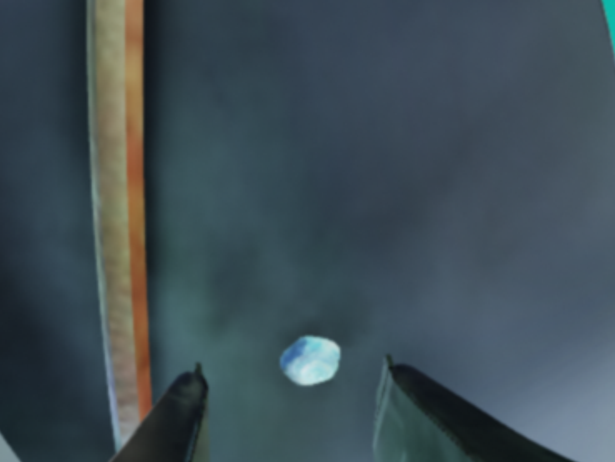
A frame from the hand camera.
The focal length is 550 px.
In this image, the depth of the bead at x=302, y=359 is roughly 93 millimeters.
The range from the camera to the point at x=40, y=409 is 101 millimeters.
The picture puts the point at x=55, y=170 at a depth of 80 millimeters.
